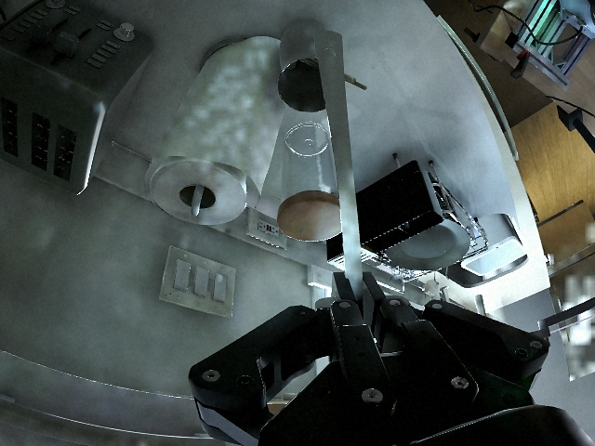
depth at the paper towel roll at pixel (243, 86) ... 34.2 cm
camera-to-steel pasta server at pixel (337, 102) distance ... 19.9 cm
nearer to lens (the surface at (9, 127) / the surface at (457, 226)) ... The surface at (9, 127)
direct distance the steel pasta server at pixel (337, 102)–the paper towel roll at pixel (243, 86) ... 19.2 cm
